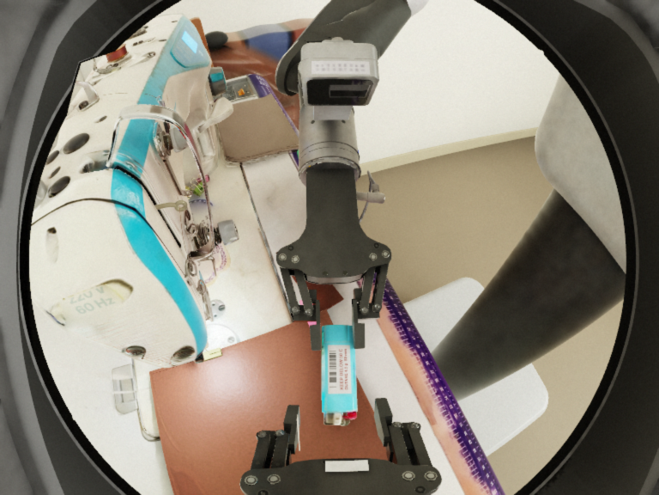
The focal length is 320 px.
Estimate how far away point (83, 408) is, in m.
0.236
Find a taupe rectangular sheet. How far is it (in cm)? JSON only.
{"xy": [254, 117], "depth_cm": 51.6}
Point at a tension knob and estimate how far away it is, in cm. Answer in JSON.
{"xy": [224, 232], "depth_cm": 20.5}
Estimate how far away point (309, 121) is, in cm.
28.1
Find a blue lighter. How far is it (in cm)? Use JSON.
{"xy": [341, 386], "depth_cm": 21.6}
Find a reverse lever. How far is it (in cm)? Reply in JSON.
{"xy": [225, 106], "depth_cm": 37.5}
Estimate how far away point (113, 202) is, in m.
0.109
